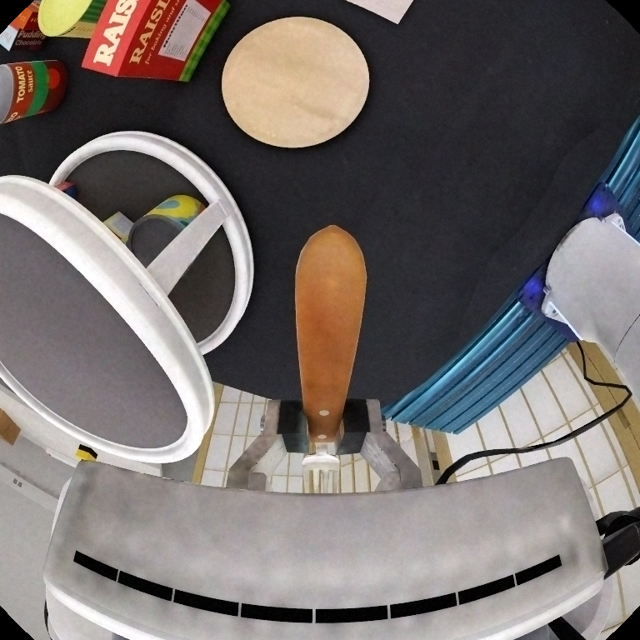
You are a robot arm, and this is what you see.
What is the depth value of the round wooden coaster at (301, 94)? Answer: 0.198 m
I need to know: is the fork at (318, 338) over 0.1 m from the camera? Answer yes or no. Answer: no
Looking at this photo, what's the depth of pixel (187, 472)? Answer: 1.588 m
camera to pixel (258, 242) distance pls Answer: 0.301 m
